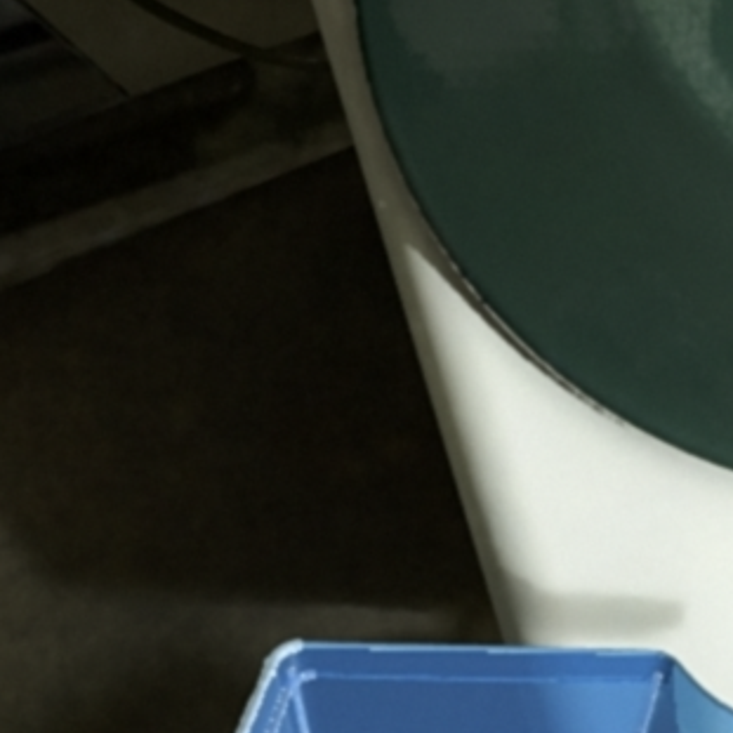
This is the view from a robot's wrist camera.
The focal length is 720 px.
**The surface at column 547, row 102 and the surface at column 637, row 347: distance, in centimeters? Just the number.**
5.5

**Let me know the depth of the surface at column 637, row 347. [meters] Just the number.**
0.143

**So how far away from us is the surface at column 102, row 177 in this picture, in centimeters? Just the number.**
110.9

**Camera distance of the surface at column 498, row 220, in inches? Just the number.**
5.8

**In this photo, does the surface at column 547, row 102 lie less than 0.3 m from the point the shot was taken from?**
yes

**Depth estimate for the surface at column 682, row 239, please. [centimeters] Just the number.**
13.8

